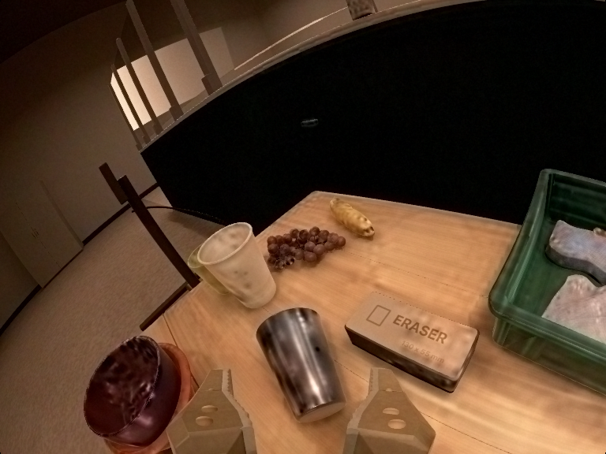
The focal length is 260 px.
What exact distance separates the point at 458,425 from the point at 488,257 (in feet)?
0.701

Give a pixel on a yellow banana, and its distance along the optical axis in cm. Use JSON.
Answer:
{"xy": [340, 212], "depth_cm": 45.0}

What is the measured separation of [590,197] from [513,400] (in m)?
0.280

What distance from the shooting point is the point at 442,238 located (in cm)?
34.3

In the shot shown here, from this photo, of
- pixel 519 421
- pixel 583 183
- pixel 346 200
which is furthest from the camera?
pixel 346 200

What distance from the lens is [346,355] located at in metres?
0.260

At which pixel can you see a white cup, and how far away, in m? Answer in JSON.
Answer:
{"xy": [247, 266], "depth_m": 0.327}

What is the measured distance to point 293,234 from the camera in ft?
1.392

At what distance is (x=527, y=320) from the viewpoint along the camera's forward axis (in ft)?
0.436

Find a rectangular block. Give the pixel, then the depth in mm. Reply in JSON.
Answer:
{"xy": [395, 332], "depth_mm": 221}

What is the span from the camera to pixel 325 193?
596 millimetres

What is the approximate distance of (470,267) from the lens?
0.923ft

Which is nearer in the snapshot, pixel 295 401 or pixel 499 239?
pixel 295 401

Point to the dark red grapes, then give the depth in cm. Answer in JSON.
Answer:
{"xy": [309, 239], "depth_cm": 44.8}

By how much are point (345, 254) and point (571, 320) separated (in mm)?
326

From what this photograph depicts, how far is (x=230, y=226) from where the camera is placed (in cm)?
37.5

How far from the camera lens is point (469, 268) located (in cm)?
28.1

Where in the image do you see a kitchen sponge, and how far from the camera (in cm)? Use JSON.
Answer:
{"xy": [574, 241], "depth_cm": 19.7}

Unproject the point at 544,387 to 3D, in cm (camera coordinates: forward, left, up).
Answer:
(13.0, -22.0, -14.6)

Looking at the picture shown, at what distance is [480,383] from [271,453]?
0.211m

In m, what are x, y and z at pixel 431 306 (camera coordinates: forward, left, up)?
(0.266, -0.148, -0.091)

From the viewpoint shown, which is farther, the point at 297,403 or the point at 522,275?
the point at 522,275
